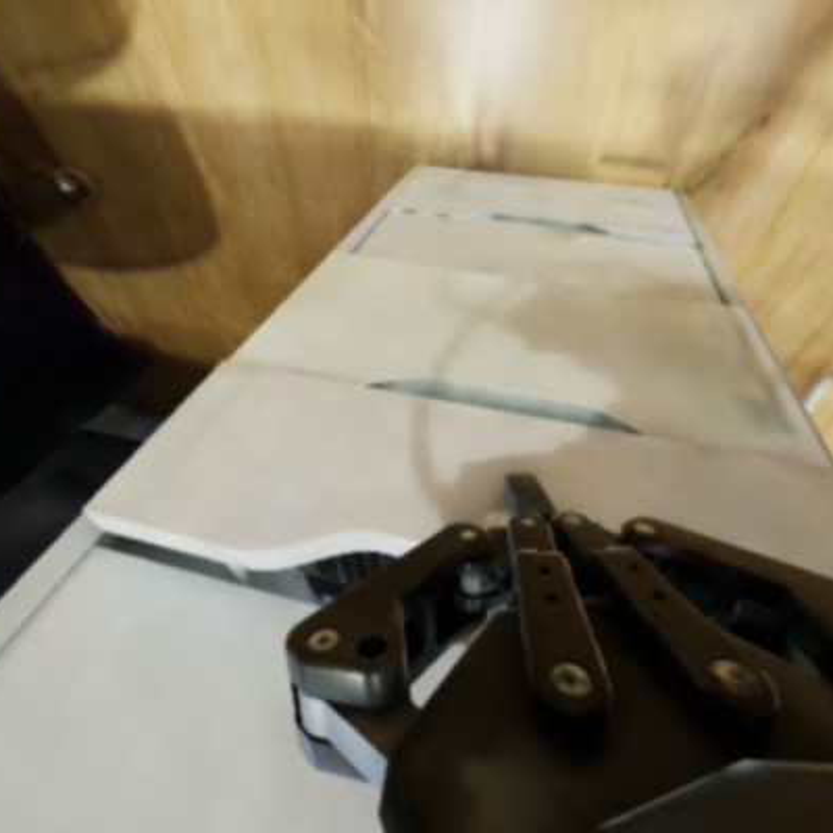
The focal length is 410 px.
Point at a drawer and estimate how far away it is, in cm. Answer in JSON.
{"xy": [623, 221], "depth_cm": 45.1}
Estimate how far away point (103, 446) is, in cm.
114.0
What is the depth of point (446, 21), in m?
0.479
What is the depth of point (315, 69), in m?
0.541
